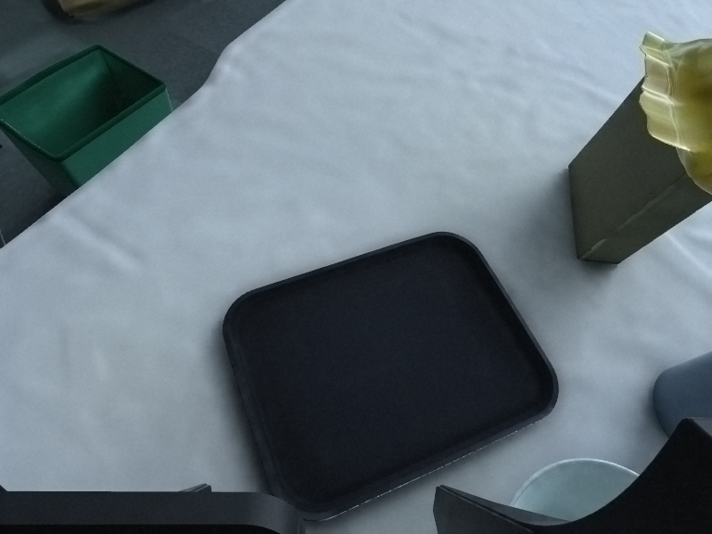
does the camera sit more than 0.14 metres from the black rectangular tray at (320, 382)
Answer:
yes
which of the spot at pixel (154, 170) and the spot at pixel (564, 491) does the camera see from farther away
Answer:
The spot at pixel (154, 170) sits farther back.
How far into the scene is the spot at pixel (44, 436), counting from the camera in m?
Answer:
0.269 metres.
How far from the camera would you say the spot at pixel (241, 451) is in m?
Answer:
It's 0.276 metres away.
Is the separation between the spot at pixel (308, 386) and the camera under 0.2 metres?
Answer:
no
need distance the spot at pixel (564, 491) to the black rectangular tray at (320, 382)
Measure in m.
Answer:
The distance is about 0.161 metres.
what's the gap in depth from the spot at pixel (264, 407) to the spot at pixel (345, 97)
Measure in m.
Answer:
The spot at pixel (345, 97) sits 0.153 metres further back.
